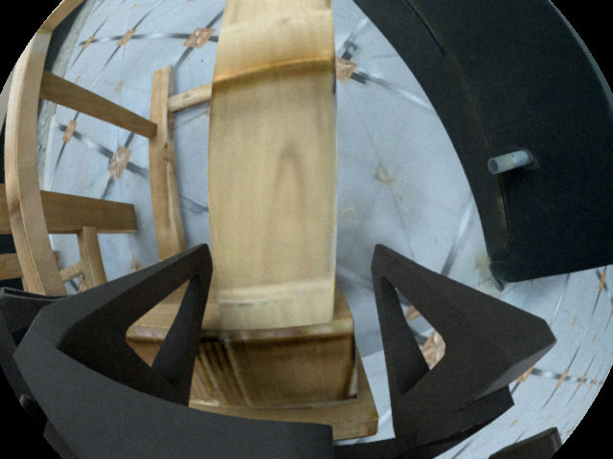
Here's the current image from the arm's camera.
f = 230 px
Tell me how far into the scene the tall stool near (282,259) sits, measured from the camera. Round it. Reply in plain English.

The depth at the tall stool near (282,259) is 3 inches.

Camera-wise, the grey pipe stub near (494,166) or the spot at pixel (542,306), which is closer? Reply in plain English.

Looking at the grey pipe stub near (494,166) and the spot at pixel (542,306), what sits nearer the lens is the grey pipe stub near (494,166).

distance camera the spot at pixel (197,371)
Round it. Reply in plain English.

The estimated depth of the spot at pixel (197,371) from the camera is 4 inches.

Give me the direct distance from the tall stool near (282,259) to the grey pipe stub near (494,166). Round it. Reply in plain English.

Taking depth into account, the tall stool near (282,259) and the grey pipe stub near (494,166) are 12 inches apart.

